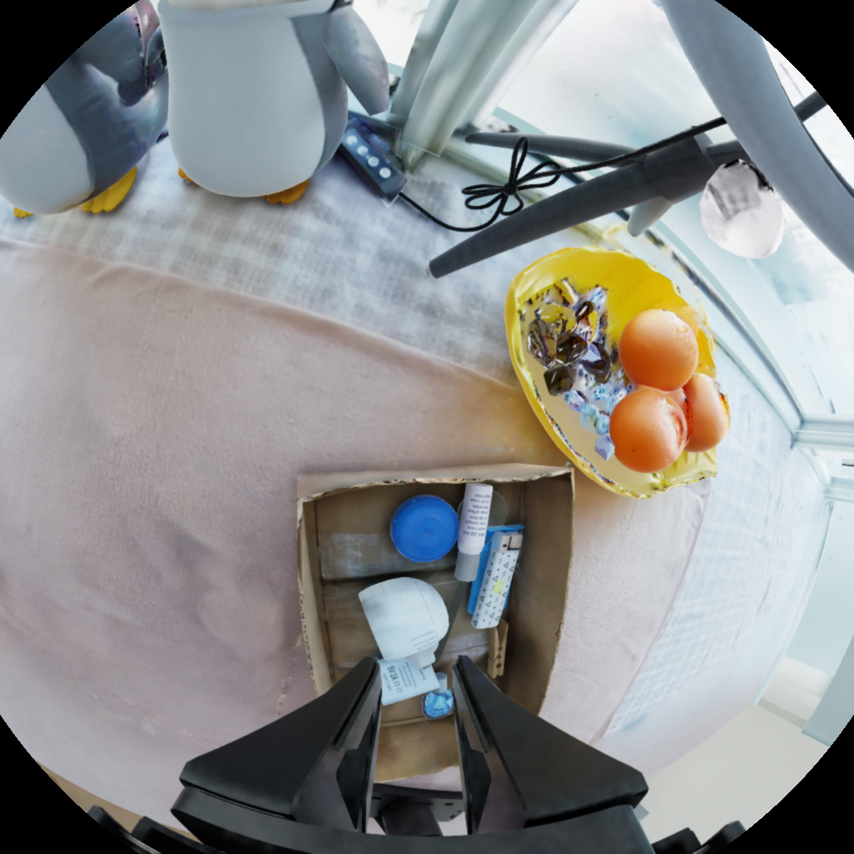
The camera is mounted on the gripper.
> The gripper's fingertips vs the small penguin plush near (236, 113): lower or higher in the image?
lower
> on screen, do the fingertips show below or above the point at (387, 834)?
above
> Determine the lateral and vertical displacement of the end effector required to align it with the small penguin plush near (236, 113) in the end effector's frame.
left 102 mm, up 255 mm
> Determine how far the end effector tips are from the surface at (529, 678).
217 mm
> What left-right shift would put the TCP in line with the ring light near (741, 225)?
right 151 mm
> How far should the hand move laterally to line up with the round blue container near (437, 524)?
right 10 mm
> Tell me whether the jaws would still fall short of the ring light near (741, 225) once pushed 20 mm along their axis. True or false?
false
